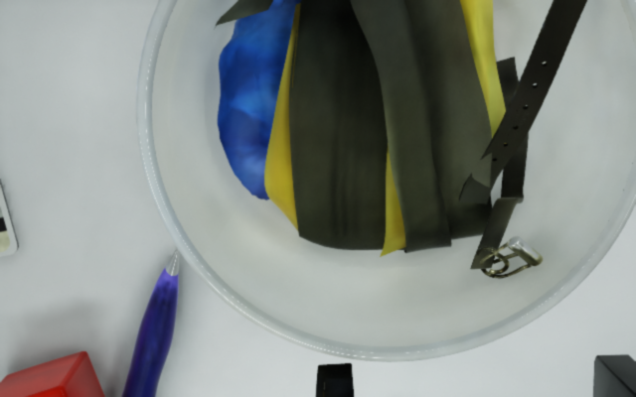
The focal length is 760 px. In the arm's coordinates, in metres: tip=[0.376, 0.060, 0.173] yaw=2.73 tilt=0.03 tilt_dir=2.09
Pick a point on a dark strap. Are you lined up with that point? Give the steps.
Dark strap: pixel (535, 69)
Going straight down, the gripper lands at: (408, 271)
Error right in the image ~ 0.019 m
Error up in the image ~ 0.069 m
Image right, in the arm's axes = (cos(yaw), sin(yaw)) = (cos(2.73), sin(2.73)) = (-0.916, 0.400)
Image up, in the arm's axes = (-sin(yaw), cos(yaw)) = (-0.400, -0.916)
Move = error right * image right + error up * image up = 0.019 * (-0.916, 0.400) + 0.069 * (-0.400, -0.916) = (-0.045, -0.056) m
New position = tip + move = (0.376, 0.060) + (-0.045, -0.056) = (0.331, 0.004) m
Distance to move = sqrt((-0.045)**2 + (-0.056)**2) = 0.072 m
Lined up (within 0.02 m)? 0.072 >= 0.02, so no
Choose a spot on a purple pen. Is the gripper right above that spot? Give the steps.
Purple pen: pixel (146, 378)
Going straight down, the gripper lands at: (408, 271)
Error right in the image ~ -0.087 m
Error up in the image ~ -0.030 m
Image right, in the arm's axes = (cos(yaw), sin(yaw)) = (cos(2.73), sin(2.73)) = (-0.916, 0.400)
Image up, in the arm's axes = (-sin(yaw), cos(yaw)) = (-0.400, -0.916)
Move = error right * image right + error up * image up = -0.087 * (-0.916, 0.400) + (-0.030) * (-0.400, -0.916) = (0.092, -0.007) m
New position = tip + move = (0.376, 0.060) + (0.092, -0.007) = (0.468, 0.053) m
Distance to move = sqrt(0.092**2 + (-0.007)**2) = 0.092 m
Lined up (within 0.02 m)? 0.092 >= 0.02, so no
